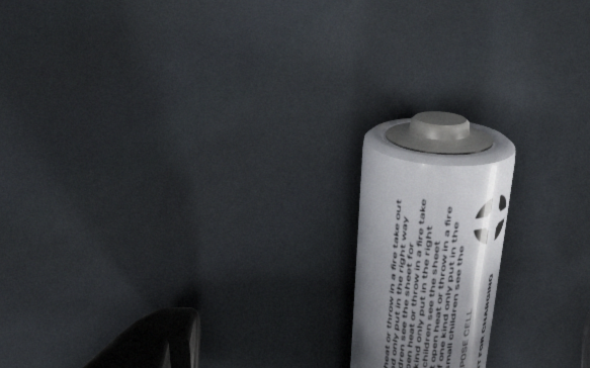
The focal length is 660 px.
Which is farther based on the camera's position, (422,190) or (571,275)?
(571,275)

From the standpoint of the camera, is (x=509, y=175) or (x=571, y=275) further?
(x=571, y=275)

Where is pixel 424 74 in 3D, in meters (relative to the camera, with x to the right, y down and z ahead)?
(0.014, -0.012, 0.069)

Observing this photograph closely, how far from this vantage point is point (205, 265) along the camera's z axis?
2.92 inches

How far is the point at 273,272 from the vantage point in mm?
76

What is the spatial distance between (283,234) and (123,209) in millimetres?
18

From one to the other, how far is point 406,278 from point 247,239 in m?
0.02

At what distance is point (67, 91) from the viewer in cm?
6.5

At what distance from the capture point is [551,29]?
69 millimetres

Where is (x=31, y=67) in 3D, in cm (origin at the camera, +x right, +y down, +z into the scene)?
(-2.6, -1.2, 6.4)

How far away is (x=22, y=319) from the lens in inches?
2.90

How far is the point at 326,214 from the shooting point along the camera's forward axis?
7.4 centimetres

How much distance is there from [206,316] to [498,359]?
0.04m

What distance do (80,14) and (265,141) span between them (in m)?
0.02

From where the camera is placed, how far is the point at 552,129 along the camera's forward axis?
7.4cm

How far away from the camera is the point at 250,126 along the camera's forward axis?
0.07 m
